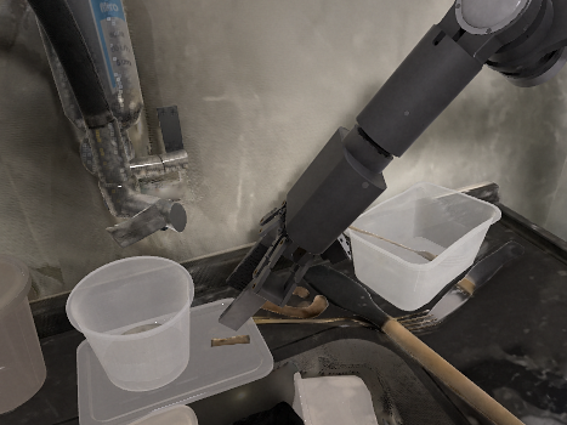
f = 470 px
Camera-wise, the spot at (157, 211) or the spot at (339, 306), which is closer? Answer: The spot at (157, 211)
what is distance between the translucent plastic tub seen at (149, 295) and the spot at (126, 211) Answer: Roughly 145 mm
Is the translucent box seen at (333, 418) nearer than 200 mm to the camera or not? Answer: No
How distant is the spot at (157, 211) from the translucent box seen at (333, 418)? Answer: Roughly 277 mm
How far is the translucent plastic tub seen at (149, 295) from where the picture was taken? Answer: Roughly 492 mm
